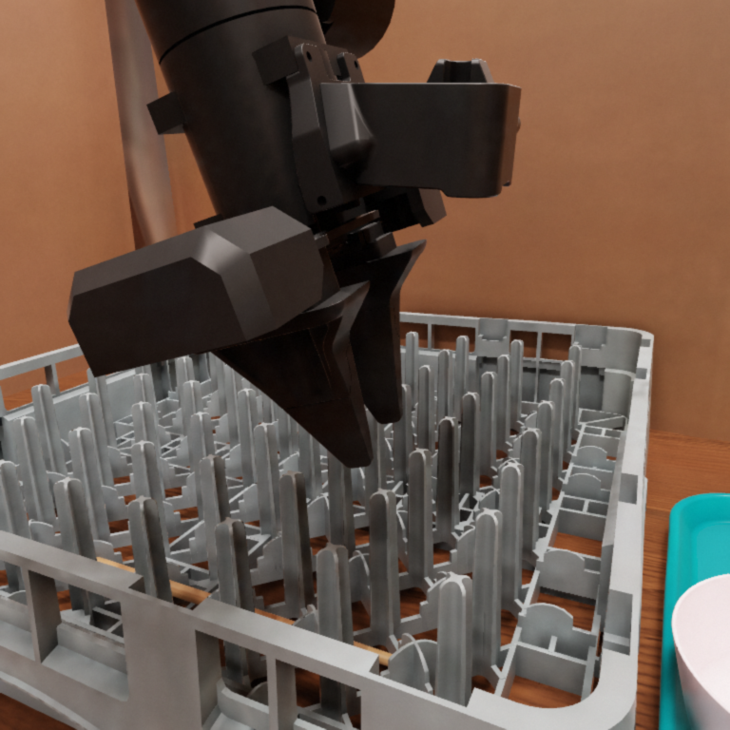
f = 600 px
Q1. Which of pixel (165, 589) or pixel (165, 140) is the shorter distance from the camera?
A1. pixel (165, 589)

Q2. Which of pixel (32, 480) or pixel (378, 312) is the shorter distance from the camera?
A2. pixel (378, 312)

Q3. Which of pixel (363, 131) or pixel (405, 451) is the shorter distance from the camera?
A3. pixel (363, 131)

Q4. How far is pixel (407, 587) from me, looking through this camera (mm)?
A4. 358 mm

